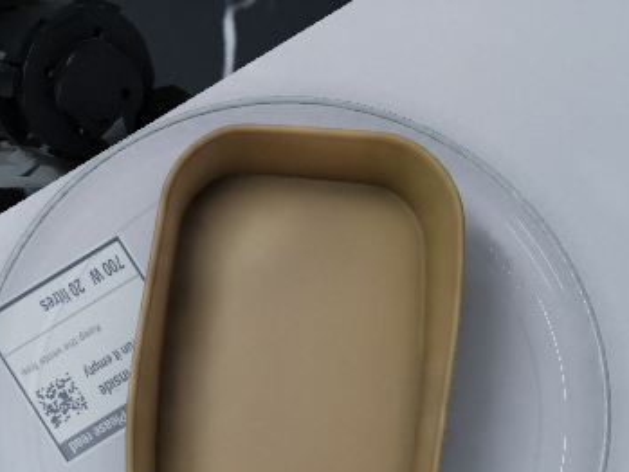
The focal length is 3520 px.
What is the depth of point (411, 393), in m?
1.344
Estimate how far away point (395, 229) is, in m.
1.356
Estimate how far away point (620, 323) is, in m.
1.366
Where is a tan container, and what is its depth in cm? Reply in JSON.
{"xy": [364, 262], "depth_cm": 135.3}
